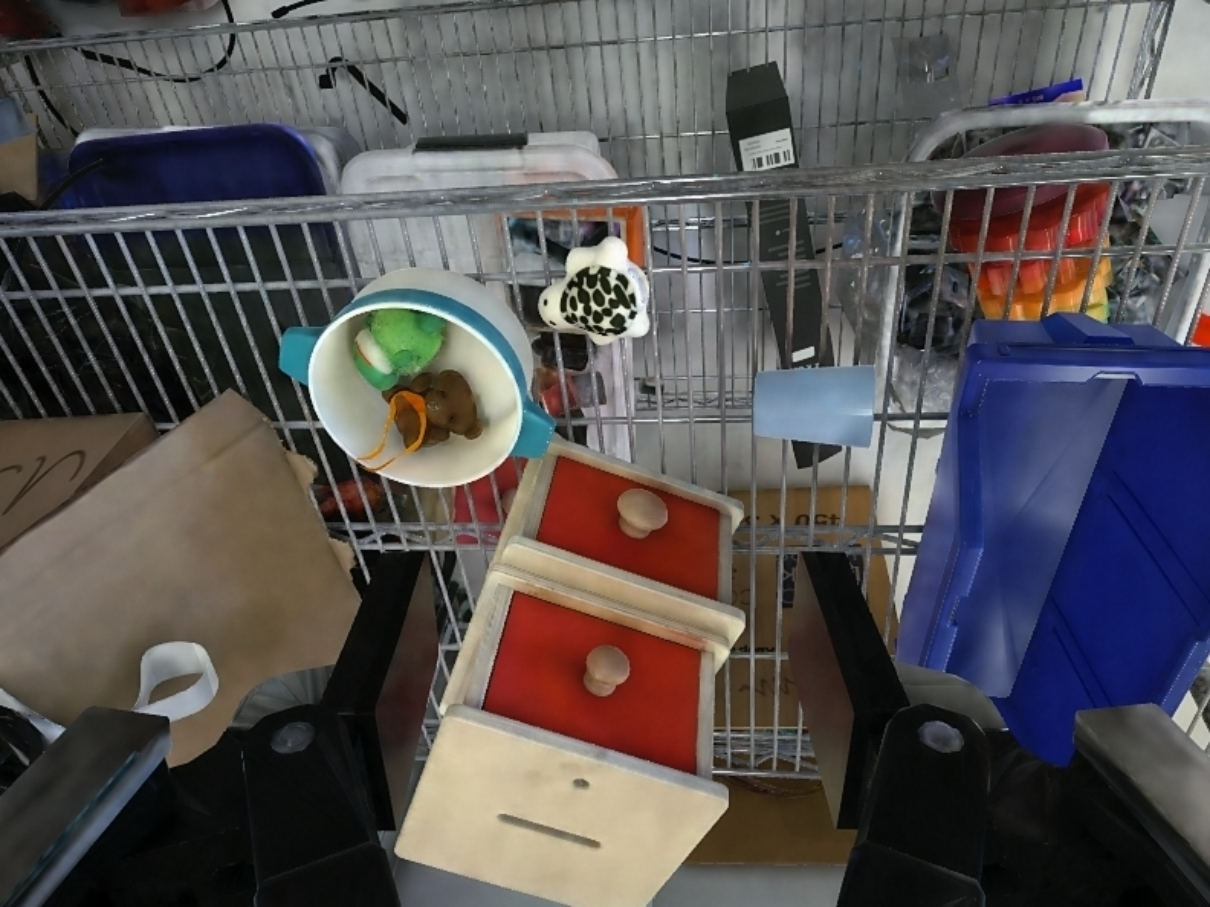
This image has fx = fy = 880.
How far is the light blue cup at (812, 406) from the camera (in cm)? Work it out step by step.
Actual size ≈ 6.7 cm
Edges: (753, 406), (873, 406)
Apparent size = 873 - 753 = 120 px
Depth = focal length × actual size / apparent size = 880 × 6.7 / 120 = 49.1 cm
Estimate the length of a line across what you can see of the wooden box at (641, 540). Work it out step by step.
Actual size ≈ 16.1 cm
Edges: (513, 498), (731, 571)
Apparent size = √((731 - 513)² + (571 - 498)²) = 230 px
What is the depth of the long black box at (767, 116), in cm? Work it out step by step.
Actual size ≈ 6.4 cm
Edges: (727, 123), (791, 113)
Apparent size = √((791 - 727)² + (123 - 113)²) = 65 px
Depth = focal length × actual size / apparent size = 880 × 6.4 / 65 = 86.6 cm
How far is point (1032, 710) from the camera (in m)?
0.660
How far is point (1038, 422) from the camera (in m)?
0.536
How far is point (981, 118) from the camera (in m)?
0.851
